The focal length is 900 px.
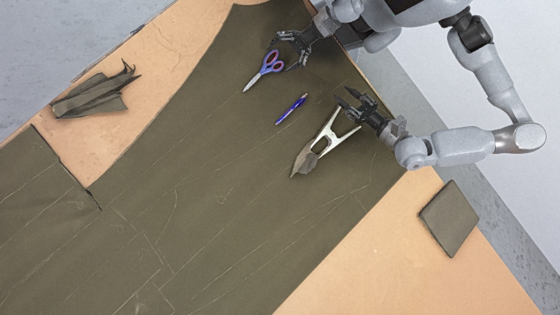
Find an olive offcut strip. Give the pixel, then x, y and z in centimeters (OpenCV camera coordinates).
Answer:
[84, 89], at (-55.1, -19.3, 253.5)

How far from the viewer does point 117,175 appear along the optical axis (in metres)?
2.564

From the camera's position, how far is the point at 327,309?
2.806m

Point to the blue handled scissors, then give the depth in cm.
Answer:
[263,69], 279.1 cm

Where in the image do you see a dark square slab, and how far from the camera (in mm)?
(451, 219), 3025 mm

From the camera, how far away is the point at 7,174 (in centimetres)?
243.1

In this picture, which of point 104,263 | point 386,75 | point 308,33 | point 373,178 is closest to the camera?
point 104,263

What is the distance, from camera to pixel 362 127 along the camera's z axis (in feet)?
9.631

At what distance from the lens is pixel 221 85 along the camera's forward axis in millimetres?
2735

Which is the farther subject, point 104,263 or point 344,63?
point 344,63

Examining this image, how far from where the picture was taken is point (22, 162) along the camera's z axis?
2.451m

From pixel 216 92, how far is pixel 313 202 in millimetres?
463

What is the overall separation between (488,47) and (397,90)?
1.450 m

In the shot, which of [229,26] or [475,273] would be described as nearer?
[229,26]

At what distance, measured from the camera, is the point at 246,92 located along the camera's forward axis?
2.769m

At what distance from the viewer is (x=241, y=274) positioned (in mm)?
2694

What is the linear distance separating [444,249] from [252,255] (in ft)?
2.284

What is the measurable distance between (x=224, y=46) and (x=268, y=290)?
0.759 metres

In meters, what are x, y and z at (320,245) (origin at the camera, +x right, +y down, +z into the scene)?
(0.127, 0.276, 2.820)

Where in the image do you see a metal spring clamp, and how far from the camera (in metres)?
(306,156), 2.816 metres

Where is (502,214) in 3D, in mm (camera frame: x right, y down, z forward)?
(1063, 270, 4282)
